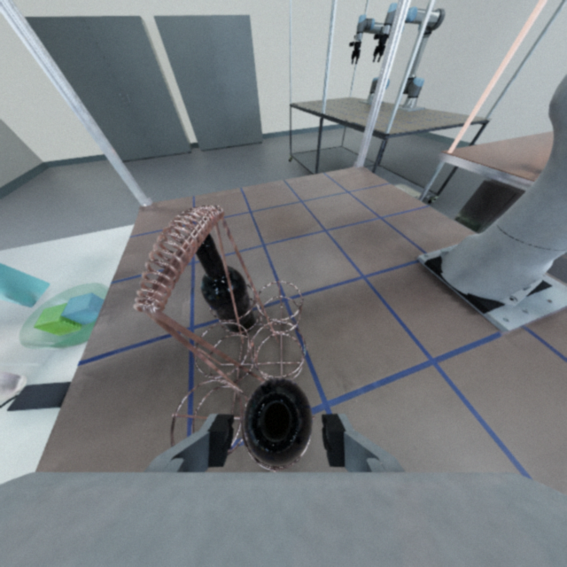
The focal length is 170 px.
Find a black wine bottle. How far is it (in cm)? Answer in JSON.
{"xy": [278, 426], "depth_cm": 27.4}
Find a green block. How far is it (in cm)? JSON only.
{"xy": [52, 315], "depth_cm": 45.8}
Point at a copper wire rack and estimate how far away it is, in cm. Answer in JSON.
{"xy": [161, 319], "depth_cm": 8.1}
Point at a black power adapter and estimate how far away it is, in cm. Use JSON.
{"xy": [53, 398], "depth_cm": 37.2}
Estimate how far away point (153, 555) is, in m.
0.041
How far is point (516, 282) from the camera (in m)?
0.344
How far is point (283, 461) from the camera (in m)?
0.141
